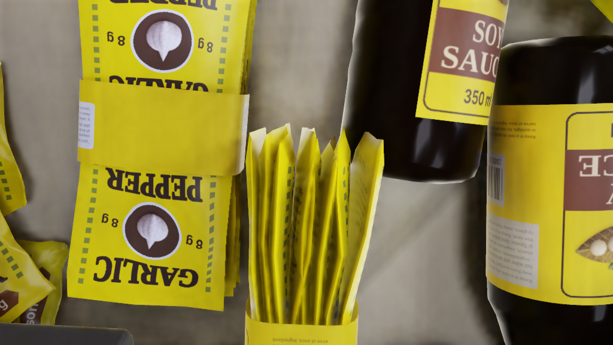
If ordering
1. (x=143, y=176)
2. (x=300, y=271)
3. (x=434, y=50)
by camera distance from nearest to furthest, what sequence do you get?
(x=300, y=271) → (x=434, y=50) → (x=143, y=176)

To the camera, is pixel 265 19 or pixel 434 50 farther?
pixel 265 19

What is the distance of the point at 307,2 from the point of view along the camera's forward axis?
247 millimetres

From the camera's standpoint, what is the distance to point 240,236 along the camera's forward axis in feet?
0.862

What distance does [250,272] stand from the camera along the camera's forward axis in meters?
0.165

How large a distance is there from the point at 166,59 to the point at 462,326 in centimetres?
18.5

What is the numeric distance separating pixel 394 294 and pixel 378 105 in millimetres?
107

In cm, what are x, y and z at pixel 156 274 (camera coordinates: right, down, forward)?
(-6.2, 4.2, 22.3)

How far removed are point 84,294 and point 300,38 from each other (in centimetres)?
14.5

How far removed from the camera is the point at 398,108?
197 millimetres

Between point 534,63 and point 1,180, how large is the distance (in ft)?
0.766

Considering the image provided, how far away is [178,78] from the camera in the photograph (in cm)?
21.5

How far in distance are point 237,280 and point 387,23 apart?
0.135 meters

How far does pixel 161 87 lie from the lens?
0.215 metres

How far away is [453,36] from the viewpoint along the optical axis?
0.191 metres

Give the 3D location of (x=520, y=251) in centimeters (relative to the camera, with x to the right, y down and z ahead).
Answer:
(8.3, 3.1, 21.2)

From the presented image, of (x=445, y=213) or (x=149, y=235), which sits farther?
(x=445, y=213)

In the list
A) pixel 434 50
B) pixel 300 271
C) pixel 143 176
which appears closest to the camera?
pixel 300 271

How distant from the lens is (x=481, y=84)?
0.199 metres

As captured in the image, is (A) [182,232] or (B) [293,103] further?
(B) [293,103]

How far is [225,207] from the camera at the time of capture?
0.225 m

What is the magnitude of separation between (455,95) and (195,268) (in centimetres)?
12.3

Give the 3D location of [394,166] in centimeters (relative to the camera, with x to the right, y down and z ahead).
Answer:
(3.3, -0.2, 20.0)
